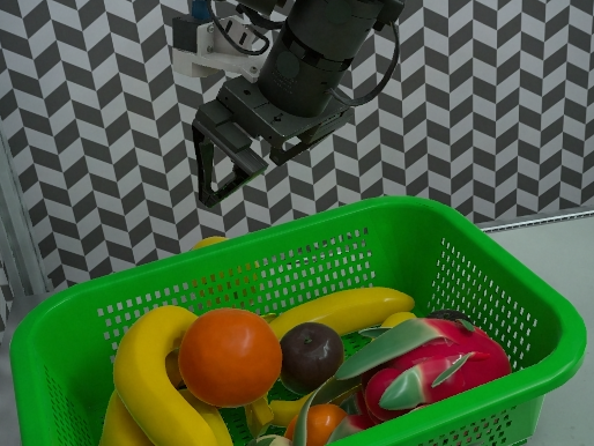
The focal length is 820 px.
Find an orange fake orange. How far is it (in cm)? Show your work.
Position in the image: (238, 351)
Edges: (178, 357), (281, 357)
Span in pixels = 281 - 178 = 103 px
Real span ≈ 7.4 cm
Depth = focal length × real span / span in pixels = 820 × 7.4 / 103 = 58.9 cm
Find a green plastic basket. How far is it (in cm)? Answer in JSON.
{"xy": [45, 377], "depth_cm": 57.9}
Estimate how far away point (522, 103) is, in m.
0.87
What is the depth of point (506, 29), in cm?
82.6
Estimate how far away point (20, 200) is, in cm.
81.5
